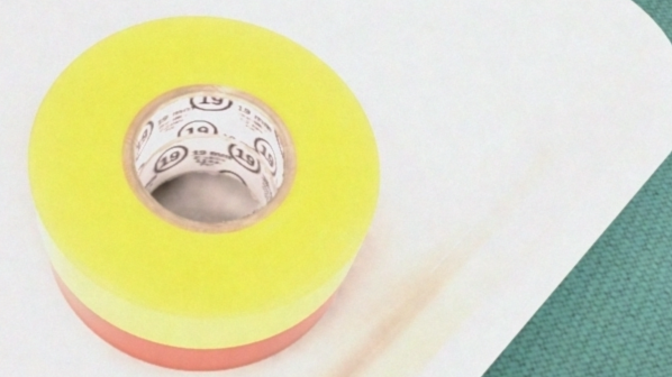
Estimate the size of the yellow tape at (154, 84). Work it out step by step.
True size ≈ 7.3 cm
Opposite edges: (29, 181), (379, 181)
Size in pixels = 379 - 29 = 350 px
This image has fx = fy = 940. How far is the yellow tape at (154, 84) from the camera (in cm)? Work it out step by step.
Depth = focal length × true size / size in pixels = 940 × 7.3 / 350 = 19.6 cm
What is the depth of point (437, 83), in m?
0.274
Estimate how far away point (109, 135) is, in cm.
20.0
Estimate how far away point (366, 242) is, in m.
0.246
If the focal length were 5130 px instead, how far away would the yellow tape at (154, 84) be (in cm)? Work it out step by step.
Depth = focal length × true size / size in pixels = 5130 × 7.3 / 350 = 107.0 cm
